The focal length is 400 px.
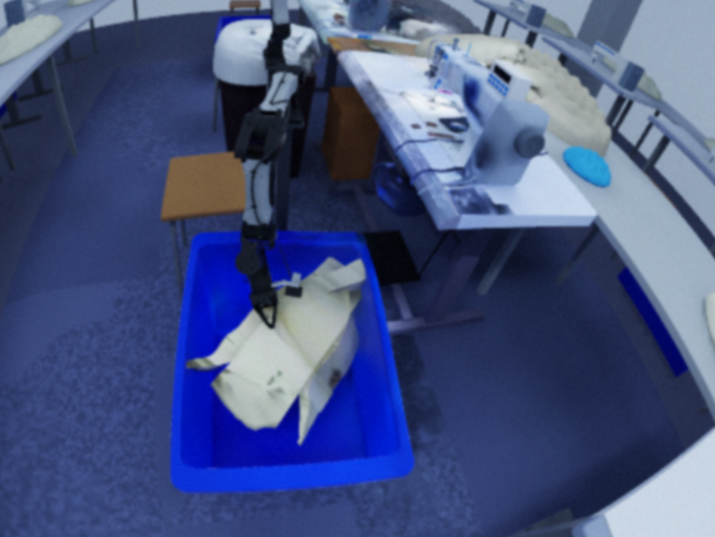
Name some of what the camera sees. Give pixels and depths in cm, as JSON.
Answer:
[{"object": "cream garment", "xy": [332, 292], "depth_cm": 115.1}, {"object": "sewing machine", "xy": [486, 142], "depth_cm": 88.0}]

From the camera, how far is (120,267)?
1533mm

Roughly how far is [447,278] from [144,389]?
113.5cm

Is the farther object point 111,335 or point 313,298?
point 111,335

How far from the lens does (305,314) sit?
1.04 meters

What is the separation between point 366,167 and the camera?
2098 mm

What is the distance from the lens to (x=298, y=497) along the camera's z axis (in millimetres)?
1070

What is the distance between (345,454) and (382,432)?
0.22m

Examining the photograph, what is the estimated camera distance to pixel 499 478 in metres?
1.19

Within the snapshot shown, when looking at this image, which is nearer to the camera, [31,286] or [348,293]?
[348,293]

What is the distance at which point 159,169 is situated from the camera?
199.8 centimetres

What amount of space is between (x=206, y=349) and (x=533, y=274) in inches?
61.75

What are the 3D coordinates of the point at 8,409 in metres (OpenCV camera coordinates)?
(-1.335, 0.496, 1.020)

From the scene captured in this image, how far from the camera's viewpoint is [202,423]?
0.99m

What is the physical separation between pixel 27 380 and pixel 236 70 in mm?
1495

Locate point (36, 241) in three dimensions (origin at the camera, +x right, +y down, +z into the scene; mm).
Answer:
(-1621, -170, 1544)

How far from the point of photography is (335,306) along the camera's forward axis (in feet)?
3.65

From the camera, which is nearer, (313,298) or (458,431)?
(313,298)
